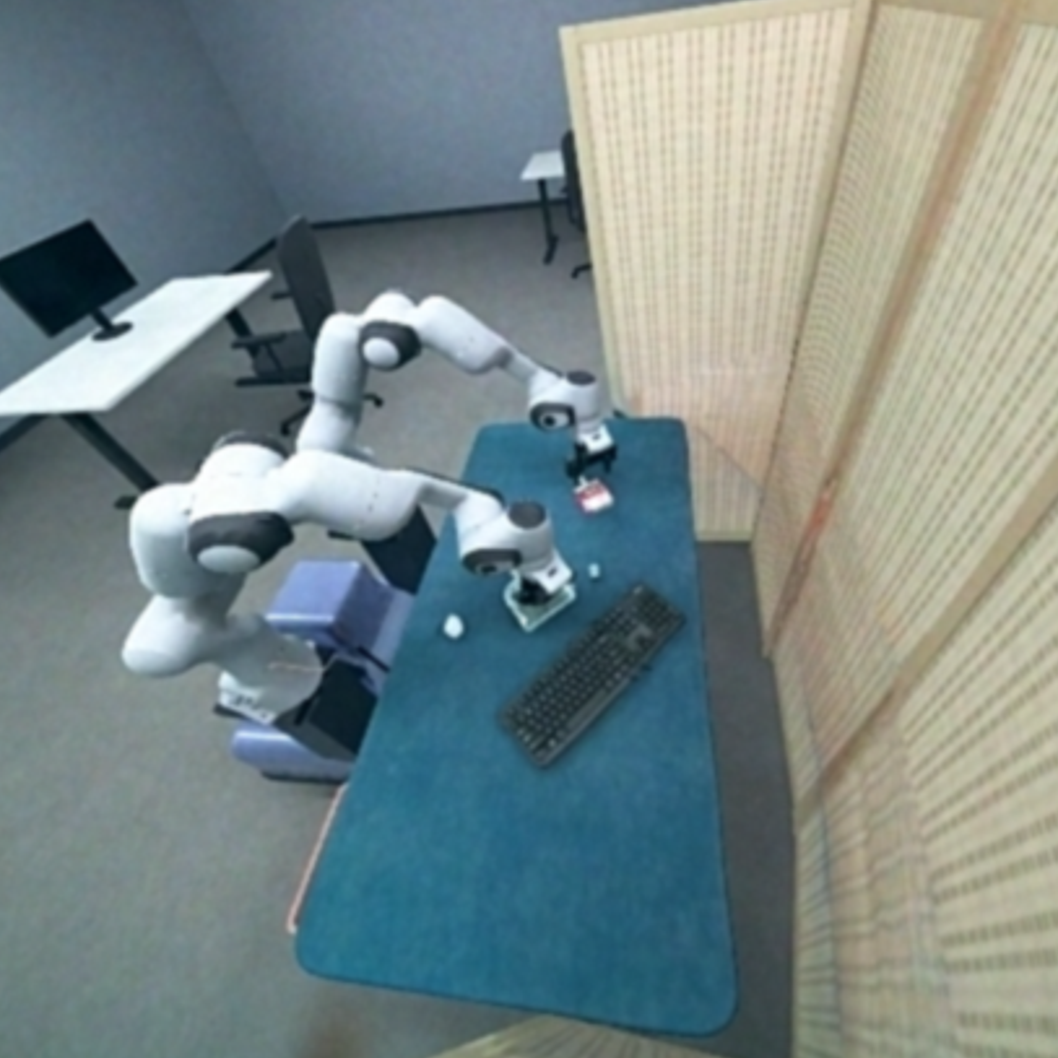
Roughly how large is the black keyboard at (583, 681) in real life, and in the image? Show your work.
Physical size ≈ 44.2 cm
Opposite edges: (518, 745), (667, 600)
Apparent size = √((667 − 518)² + (745 − 600)²) = 208 px
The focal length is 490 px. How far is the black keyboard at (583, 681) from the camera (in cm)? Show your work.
Depth = focal length × physical size ÷ apparent size = 490 × 44.2 ÷ 208 = 104.1 cm
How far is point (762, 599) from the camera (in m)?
1.844
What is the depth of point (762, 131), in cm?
110.6
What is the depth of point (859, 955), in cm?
81.4
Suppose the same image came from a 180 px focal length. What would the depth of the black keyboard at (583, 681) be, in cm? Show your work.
Depth = focal length × physical size ÷ apparent size = 180 × 44.2 ÷ 208 = 38.3 cm
